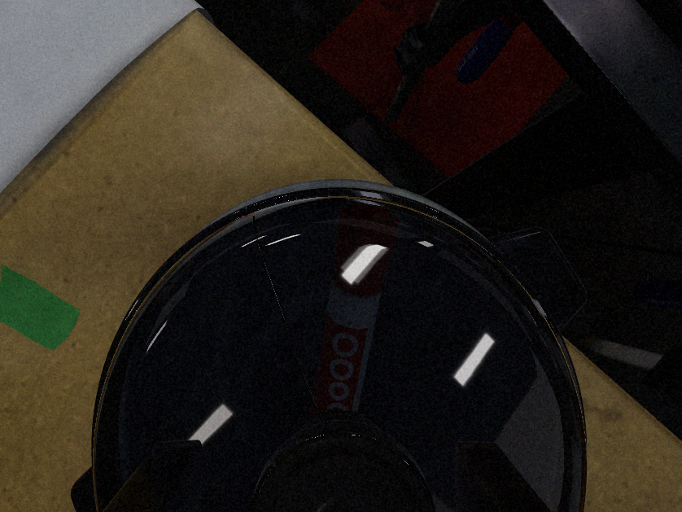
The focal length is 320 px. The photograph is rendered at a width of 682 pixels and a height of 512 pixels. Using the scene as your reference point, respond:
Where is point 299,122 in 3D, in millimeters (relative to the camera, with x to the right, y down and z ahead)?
(-22, -71, 155)

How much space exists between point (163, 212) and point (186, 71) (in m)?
0.075

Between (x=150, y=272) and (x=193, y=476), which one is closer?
(x=193, y=476)

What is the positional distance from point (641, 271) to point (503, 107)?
0.572 metres

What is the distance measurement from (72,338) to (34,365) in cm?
2.0

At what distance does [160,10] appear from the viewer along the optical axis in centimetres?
14.8

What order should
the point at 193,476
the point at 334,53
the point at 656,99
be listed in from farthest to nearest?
the point at 334,53 > the point at 656,99 > the point at 193,476

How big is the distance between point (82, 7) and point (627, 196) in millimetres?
1204

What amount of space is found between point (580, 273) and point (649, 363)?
775mm

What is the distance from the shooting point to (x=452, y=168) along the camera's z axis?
2.933 ft

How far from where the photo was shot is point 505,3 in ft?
0.632

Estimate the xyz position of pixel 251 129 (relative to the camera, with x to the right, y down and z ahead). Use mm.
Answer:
(-47, -67, 154)

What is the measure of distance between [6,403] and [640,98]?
327mm

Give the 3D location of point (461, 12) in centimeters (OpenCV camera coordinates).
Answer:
(8.0, -16.7, 19.9)

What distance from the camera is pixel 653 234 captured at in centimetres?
92.1

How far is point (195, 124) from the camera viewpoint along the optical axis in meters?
0.153

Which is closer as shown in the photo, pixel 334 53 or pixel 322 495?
pixel 322 495

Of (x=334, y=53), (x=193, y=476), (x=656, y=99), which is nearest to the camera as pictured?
(x=193, y=476)

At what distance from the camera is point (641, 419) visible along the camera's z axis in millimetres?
164

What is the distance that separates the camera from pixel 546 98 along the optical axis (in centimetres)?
90.4

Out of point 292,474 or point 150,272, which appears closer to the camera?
point 292,474

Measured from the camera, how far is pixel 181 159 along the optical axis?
6.01 inches

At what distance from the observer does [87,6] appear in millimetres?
142
